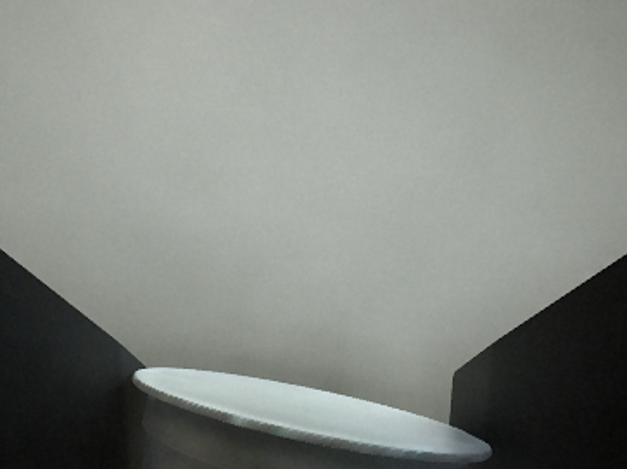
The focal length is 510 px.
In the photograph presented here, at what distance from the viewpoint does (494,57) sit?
15.6 centimetres

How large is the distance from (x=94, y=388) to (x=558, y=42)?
0.165 meters

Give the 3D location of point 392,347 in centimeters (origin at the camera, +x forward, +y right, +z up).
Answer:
(12.5, 1.9, -2.7)

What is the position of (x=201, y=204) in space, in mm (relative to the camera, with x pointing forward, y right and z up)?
(127, -28, 8)

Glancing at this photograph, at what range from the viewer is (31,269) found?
116 mm

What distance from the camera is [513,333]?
0.207 feet

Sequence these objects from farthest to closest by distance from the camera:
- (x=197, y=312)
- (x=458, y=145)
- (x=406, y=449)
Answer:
1. (x=458, y=145)
2. (x=197, y=312)
3. (x=406, y=449)

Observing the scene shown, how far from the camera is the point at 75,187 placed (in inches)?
4.85

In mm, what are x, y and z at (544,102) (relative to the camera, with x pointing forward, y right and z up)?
(153, 69, 39)

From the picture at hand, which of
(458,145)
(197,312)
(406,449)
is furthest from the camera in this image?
(458,145)

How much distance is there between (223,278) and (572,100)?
116mm

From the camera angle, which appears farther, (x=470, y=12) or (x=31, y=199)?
(x=470, y=12)

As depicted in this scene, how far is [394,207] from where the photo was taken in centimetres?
13.5

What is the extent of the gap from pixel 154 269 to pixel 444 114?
0.297ft

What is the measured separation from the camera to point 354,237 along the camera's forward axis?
0.430ft

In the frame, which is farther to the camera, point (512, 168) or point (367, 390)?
point (512, 168)

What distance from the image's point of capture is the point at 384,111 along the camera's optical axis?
0.144 metres

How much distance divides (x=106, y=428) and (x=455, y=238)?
0.322 feet

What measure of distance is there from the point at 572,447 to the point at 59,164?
120 mm

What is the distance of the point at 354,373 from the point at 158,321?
0.047 m

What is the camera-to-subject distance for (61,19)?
13.6 centimetres

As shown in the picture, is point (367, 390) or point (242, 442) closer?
point (242, 442)

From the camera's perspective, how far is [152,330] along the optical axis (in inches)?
4.59
